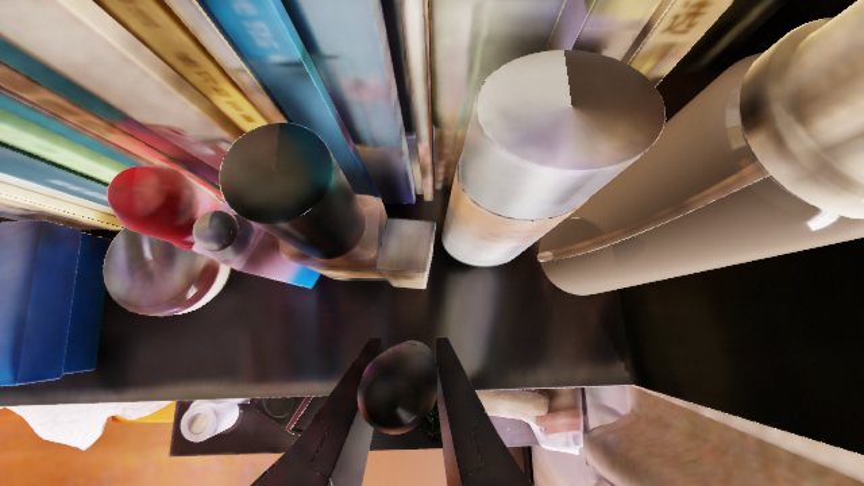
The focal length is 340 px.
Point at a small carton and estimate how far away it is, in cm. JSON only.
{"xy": [411, 246], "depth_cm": 11.4}
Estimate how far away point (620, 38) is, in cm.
7.9
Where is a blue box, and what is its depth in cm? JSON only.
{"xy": [76, 344], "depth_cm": 15.5}
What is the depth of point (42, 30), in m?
0.066
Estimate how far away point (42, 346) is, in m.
0.140
